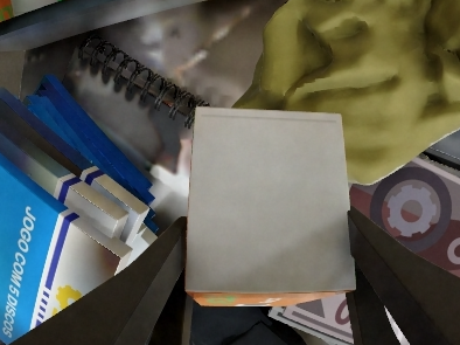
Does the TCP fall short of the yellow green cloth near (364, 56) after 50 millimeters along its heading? Yes
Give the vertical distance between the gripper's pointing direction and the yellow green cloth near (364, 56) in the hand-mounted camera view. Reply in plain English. Seen from the wrist camera, the yellow green cloth near (364, 56) sits off the gripper axis vertically, at 17 millimeters up.
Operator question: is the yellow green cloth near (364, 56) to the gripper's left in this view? No
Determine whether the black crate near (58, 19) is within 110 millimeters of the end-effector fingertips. No
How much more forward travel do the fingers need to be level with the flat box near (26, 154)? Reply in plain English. Along where the gripper points, the separation between its tips and the flat box near (26, 154) is 75 millimeters.
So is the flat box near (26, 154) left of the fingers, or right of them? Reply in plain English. The side of the gripper that the flat box near (26, 154) is on is the left.
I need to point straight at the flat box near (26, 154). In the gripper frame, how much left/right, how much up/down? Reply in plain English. To line the gripper up with the flat box near (26, 154) in its own frame, it should move 126 millimeters left and 21 millimeters down.
